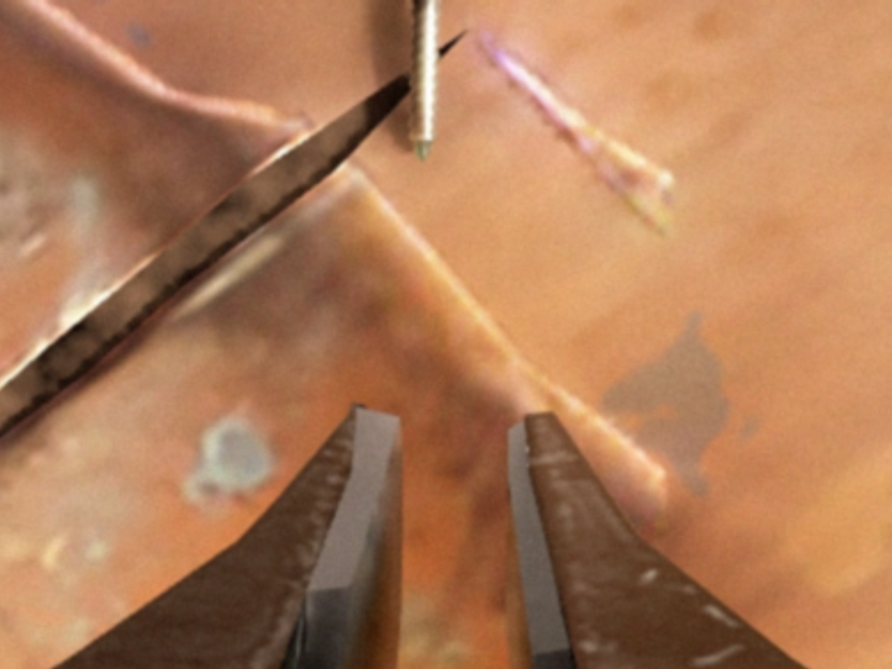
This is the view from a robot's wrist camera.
1. how far forward must the claw go to be level with the silver screw
6.6 cm
2. how far is the hand from the spot at pixel column 465, row 635 at the finger tips
9.8 cm
3. The spot at pixel column 755, row 555 closer than 17 cm to the fingertips?
Yes
4. Gripper pointing at the silver screw with under 5 cm of offset from its axis?
Yes
